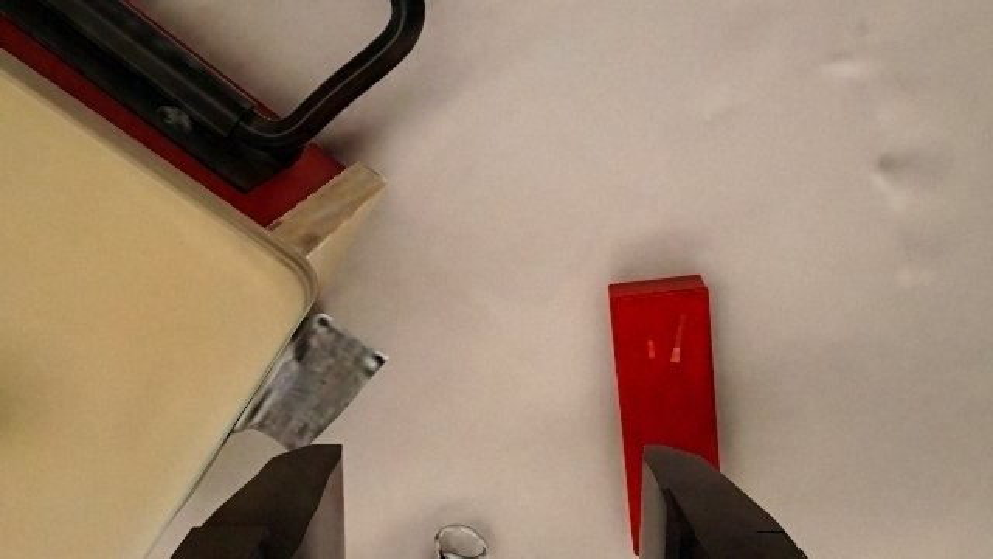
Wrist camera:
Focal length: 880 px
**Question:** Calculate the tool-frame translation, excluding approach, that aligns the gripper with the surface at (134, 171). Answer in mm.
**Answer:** It's 68 millimeters left and 58 millimeters up.

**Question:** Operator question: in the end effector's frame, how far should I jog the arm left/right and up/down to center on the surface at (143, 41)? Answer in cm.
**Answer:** Move 8.5 centimeters left and 8.4 centimeters up.

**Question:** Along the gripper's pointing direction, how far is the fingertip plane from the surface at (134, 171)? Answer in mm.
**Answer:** Still 21 millimeters.

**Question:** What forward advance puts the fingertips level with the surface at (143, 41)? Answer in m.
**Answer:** Close to 0.074 meters.

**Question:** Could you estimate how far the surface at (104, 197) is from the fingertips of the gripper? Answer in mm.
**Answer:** Around 94 millimeters to the surface at (104, 197).

